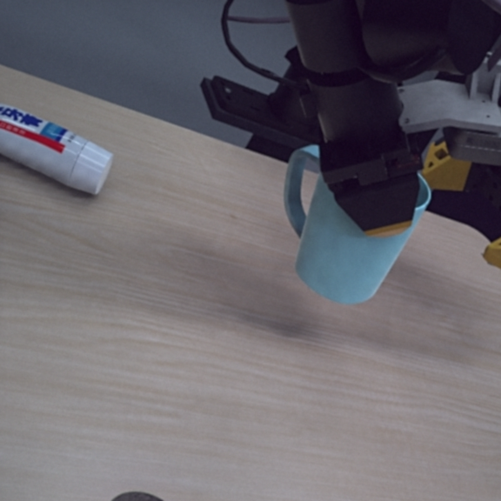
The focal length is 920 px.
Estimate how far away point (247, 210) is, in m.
0.904
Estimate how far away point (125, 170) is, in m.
0.841
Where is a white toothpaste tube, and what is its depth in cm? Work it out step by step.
Position in the image: (57, 155)
Opposite edges: (38, 171), (60, 126)
Apparent span = sqrt((60 - 38)**2 + (171 - 126)**2) = 50 px
Physical span ~ 4.1 cm
Depth = focal length * physical span / apparent span = 920 * 4.1 / 50 = 75.4 cm
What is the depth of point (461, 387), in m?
0.848
